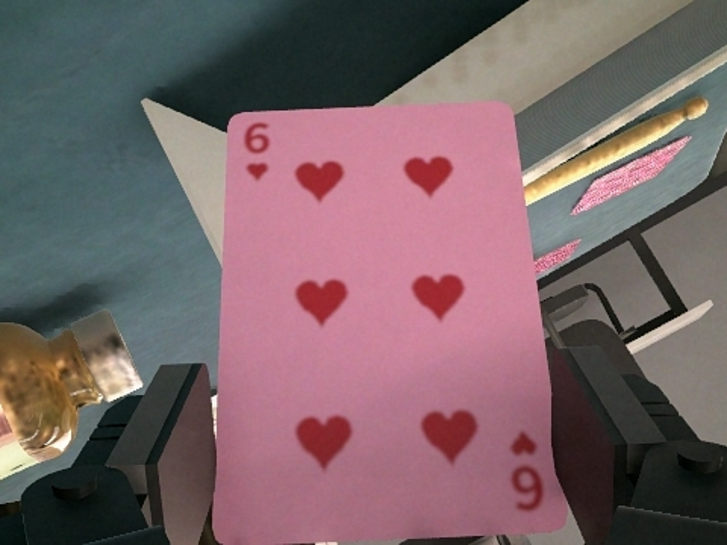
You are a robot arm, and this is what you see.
The estimated distance from the wooden drumstick located at (642, 138) to the pink card located at (379, 426) is 55.7 cm.
The estimated distance from the point at (120, 120) to the point at (365, 501) is 21.5 cm.
The estimated distance from the point at (708, 129) to the point at (61, 483) is 79.3 cm.
The estimated distance from the point at (171, 536) to the point at (632, 156) is 70.2 cm.
The camera depth at the pink card located at (379, 426) is 16.1 cm.
The wooden drumstick located at (642, 138) is at a depth of 66.9 cm.
